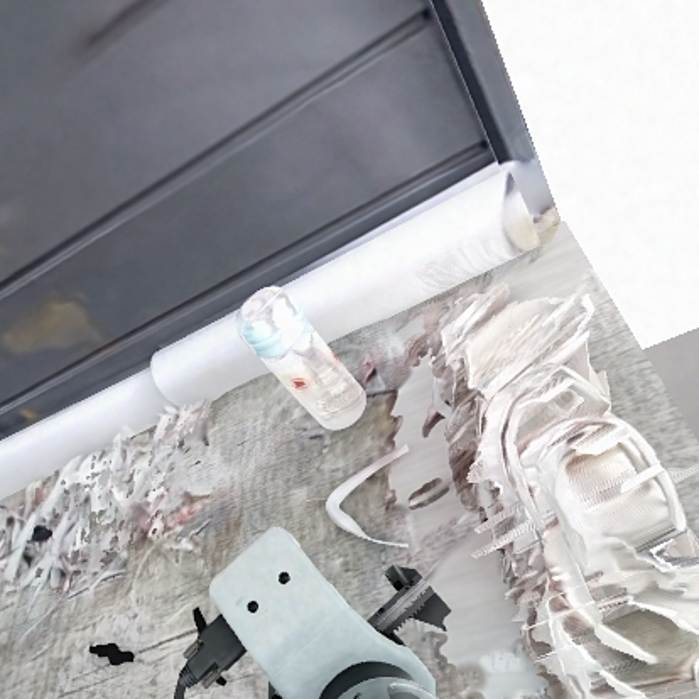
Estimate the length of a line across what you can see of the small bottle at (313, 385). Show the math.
Actual size ≈ 6.5 cm
Endpoints: (297, 400), (340, 361)
Size in the image = √((340 − 297)² + (400 − 361)²) = 58 px
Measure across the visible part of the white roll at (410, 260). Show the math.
Actual size ≈ 9.8 cm
Endpoints: (394, 228), (429, 298)
Size in the image = √((429 − 394)² + (298 − 228)²) = 78 px
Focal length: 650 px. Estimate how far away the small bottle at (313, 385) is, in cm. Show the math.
Depth = focal length × actual size ÷ size in the image = 650 × 6.5 ÷ 58 = 72.8 cm
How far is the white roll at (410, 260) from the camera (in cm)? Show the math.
Depth = focal length × actual size ÷ size in the image = 650 × 9.8 ÷ 78 = 81.7 cm
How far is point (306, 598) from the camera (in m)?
0.295
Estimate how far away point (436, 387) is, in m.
0.651
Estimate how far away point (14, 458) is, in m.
0.992
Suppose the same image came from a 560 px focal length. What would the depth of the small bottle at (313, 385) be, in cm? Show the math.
Depth = focal length × actual size ÷ size in the image = 560 × 6.5 ÷ 58 = 62.8 cm
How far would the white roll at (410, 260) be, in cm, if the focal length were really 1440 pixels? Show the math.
Depth = focal length × actual size ÷ size in the image = 1440 × 9.8 ÷ 78 = 180.9 cm
